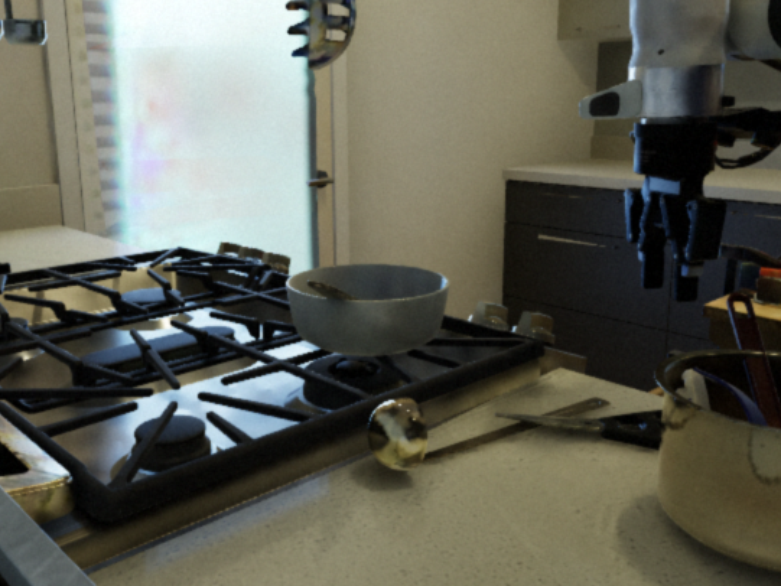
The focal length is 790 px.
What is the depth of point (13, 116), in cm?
185.2
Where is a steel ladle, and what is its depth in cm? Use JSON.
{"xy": [393, 417], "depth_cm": 63.9}
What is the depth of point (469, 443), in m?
0.705
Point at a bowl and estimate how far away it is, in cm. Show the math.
Location: (376, 326)
Edges: (290, 310), (444, 310)
Apparent span = 444 - 290 = 154 px
Actual span ≈ 16.2 cm
Distance from the camera = focal length × actual span / apparent span = 790 × 16.2 / 154 = 83.1 cm
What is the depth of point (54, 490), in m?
0.540
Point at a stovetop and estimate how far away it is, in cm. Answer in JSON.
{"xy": [246, 296], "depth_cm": 106.1}
